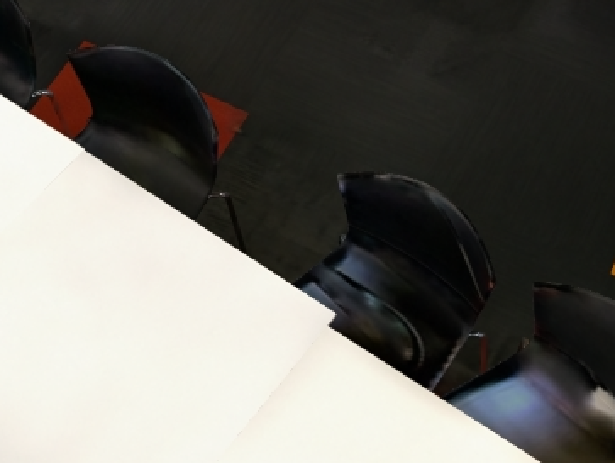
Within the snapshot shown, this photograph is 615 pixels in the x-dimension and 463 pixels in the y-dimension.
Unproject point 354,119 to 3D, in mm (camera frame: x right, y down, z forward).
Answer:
(150, -354, 4653)

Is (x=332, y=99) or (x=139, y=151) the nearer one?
(x=139, y=151)

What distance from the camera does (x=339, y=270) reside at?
3.83 meters

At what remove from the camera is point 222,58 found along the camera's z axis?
4.75 metres

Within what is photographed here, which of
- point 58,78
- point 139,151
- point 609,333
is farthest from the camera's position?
point 58,78

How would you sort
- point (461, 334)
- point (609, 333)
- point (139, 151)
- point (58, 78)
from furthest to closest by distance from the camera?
point (58, 78) → point (139, 151) → point (461, 334) → point (609, 333)

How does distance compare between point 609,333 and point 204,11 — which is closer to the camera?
point 609,333

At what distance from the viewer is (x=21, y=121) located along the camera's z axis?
145.62 inches

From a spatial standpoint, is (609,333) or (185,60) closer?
(609,333)

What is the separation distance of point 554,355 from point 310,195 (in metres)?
1.08

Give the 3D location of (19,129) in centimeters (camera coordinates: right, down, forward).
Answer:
(-72.9, -25.8, 368.4)

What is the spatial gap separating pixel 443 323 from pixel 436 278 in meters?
0.11

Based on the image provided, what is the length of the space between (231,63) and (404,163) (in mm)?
663

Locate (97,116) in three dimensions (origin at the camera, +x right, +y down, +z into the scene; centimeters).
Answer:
(-57.7, -31.7, 400.7)

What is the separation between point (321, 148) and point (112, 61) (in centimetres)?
98.9

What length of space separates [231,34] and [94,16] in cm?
46.1

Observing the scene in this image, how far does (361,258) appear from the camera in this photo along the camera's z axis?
12.610 feet

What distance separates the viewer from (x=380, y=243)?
12.536ft

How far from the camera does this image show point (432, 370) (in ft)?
12.06

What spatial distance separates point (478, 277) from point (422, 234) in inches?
7.81

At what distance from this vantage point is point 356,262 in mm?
3841

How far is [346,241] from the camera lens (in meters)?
3.86

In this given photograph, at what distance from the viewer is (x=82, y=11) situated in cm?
483.0
